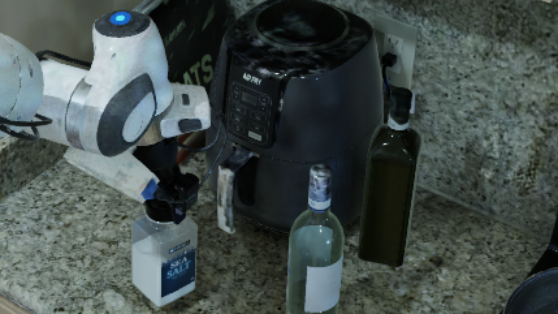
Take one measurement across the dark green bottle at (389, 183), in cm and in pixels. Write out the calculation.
Physical span ≈ 7.5 cm
Edge pixels: (365, 180), (416, 187)
Apparent span = √((416 − 365)² + (187 − 180)²) = 51 px
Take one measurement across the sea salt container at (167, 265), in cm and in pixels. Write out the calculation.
Physical span ≈ 9.7 cm
Edge pixels: (131, 259), (196, 259)
Apparent span = 196 − 131 = 65 px
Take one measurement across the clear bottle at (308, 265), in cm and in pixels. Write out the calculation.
Physical span ≈ 7.5 cm
Edge pixels: (287, 264), (341, 268)
Apparent span = √((341 − 287)² + (268 − 264)²) = 54 px
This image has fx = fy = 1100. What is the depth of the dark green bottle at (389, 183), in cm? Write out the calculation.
Distance from the camera = focal length × physical span / apparent span = 1100 × 7.5 / 51 = 161.8 cm
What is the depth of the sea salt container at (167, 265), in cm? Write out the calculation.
Distance from the camera = focal length × physical span / apparent span = 1100 × 9.7 / 65 = 164.2 cm
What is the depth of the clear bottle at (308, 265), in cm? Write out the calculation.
Distance from the camera = focal length × physical span / apparent span = 1100 × 7.5 / 54 = 152.8 cm
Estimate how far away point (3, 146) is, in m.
1.819
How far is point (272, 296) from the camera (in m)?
1.682
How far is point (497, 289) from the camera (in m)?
1.684
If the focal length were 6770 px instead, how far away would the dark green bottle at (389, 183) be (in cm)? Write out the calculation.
Distance from the camera = focal length × physical span / apparent span = 6770 × 7.5 / 51 = 995.6 cm
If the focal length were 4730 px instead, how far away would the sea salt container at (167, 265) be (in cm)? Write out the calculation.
Distance from the camera = focal length × physical span / apparent span = 4730 × 9.7 / 65 = 705.9 cm
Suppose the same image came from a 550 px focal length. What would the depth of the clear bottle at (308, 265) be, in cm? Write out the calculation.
Distance from the camera = focal length × physical span / apparent span = 550 × 7.5 / 54 = 76.4 cm
